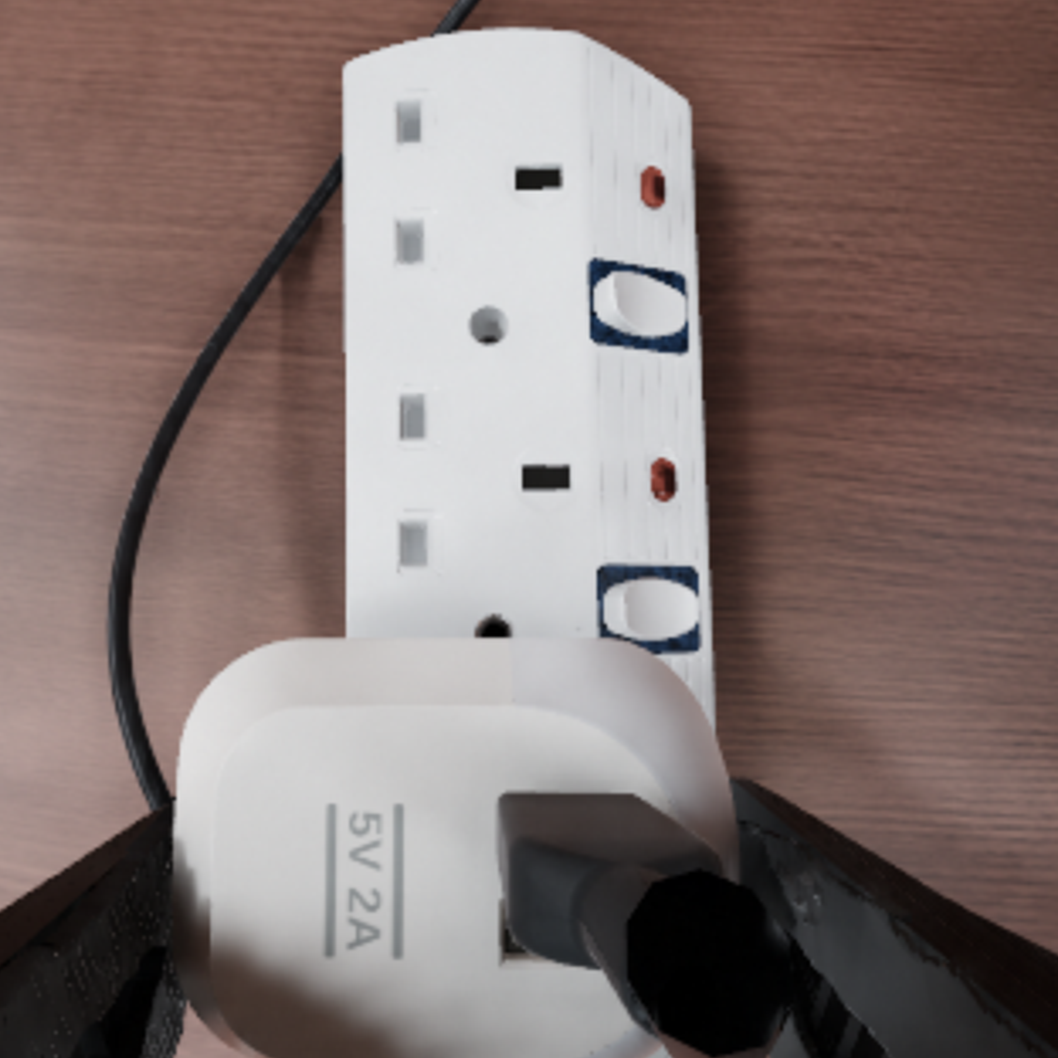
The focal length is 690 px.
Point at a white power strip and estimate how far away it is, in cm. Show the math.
Pixel: (561, 330)
Opposite edges: (346, 381), (701, 379)
Span in pixels = sqrt((701 - 346)^2 + (381 - 379)^2) = 355 px
Physical span: about 6.5 cm
Depth = focal length * physical span / span in pixels = 690 * 6.5 / 355 = 12.6 cm
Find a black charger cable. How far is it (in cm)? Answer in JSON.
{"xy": [723, 1029], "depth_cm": 2.9}
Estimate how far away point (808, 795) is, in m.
0.140
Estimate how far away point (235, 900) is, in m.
0.071
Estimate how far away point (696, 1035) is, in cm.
3.0
